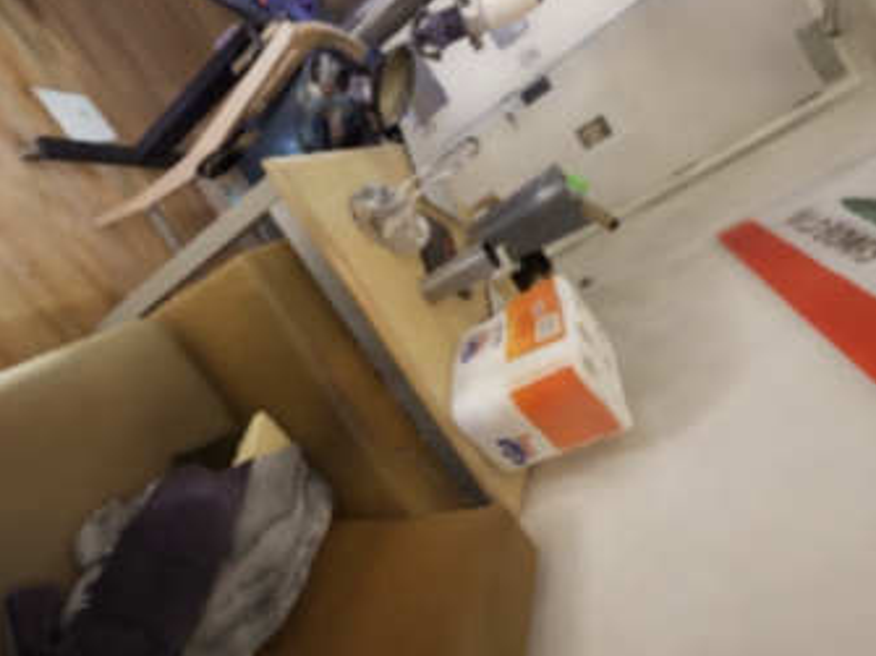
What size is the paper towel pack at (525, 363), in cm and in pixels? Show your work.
Physical size ≈ 34.2 cm
Edges: (505, 305), (557, 454)
Size in the image = √((557 − 505)² + (454 − 305)²) = 158 px
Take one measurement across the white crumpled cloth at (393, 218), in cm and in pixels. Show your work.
Physical size ≈ 20.1 cm
Edges: (363, 188), (423, 248)
Size in the image = √((423 − 363)² + (248 − 188)²) = 85 px
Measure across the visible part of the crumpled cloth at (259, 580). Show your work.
Physical size ≈ 12.3 cm
Edges: (222, 565), (298, 596)
Size in the image = √((298 − 222)² + (596 − 565)²) = 82 px
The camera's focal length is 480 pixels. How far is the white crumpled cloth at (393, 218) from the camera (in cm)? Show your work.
Distance from the camera = focal length × physical size ÷ size in the image = 480 × 20.1 ÷ 85 = 113.5 cm
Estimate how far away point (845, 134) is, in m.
1.974
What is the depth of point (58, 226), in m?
1.309
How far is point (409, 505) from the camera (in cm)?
89.2
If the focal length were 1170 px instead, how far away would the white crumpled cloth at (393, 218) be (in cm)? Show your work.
Distance from the camera = focal length × physical size ÷ size in the image = 1170 × 20.1 ÷ 85 = 276.7 cm
